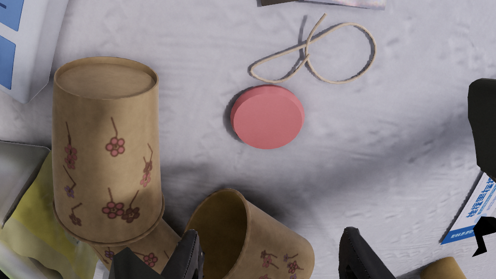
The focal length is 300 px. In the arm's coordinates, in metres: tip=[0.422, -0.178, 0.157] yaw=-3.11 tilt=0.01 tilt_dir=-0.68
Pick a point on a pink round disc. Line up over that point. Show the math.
Pink round disc: pixel (281, 120)
Going straight down, the gripper lands at: (266, 129)
Gap right in the picture ≈ 0.008 m
Gap up in the picture ≈ 0.006 m
Picture right, in the arm's axes = (cos(yaw), sin(yaw)) = (cos(-3.11), sin(-3.11)) = (-1.000, -0.032)
Picture up, in the arm's axes = (-sin(yaw), cos(yaw)) = (0.032, -1.000)
Move = gap right × picture right + gap up × picture up = 0.008 × (-1.000, -0.032) + 0.006 × (0.032, -1.000) = (-0.008, -0.006) m
Target = tip + move = (0.422, -0.178) + (-0.008, -0.006) = (0.414, -0.184) m
Length of the move = √((-0.008)² + (-0.006)²) = 0.010 m
Lined up to begin with (within 0.02 m)? 0.010 < 0.02, so yes
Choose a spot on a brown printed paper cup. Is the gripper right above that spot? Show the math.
Brown printed paper cup: pixel (93, 128)
Going straight down, the gripper lands at: (266, 129)
Gap right in the picture ≈ -0.072 m
Gap up in the picture ≈ 0.032 m
Picture right, in the arm's axes = (cos(yaw), sin(yaw)) = (cos(-3.11), sin(-3.11)) = (-1.000, -0.032)
Picture up, in the arm's axes = (-sin(yaw), cos(yaw)) = (0.032, -1.000)
Move = gap right × picture right + gap up × picture up = -0.072 × (-1.000, -0.032) + 0.032 × (0.032, -1.000) = (0.073, -0.030) m
Target = tip + move = (0.422, -0.178) + (0.073, -0.030) = (0.495, -0.208) m
Length of the move = √(0.073² + (-0.030)²) = 0.079 m
Lined up (within 0.02 m)? 0.079 ≥ 0.02, so no
